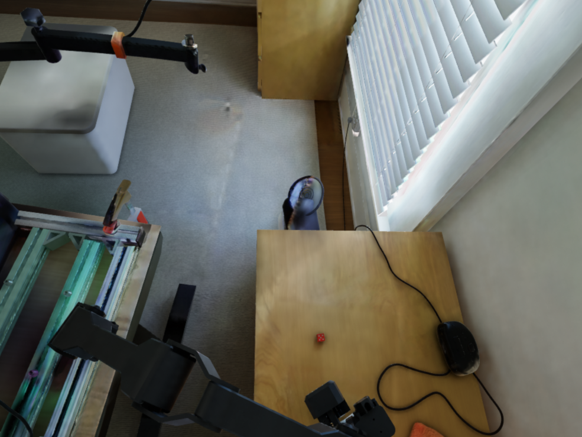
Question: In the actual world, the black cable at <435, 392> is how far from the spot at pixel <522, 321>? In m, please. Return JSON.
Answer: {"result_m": 0.23}

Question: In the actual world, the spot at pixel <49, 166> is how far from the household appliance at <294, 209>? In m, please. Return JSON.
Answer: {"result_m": 1.20}

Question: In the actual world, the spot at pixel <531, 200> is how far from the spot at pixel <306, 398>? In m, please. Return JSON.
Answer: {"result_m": 0.54}

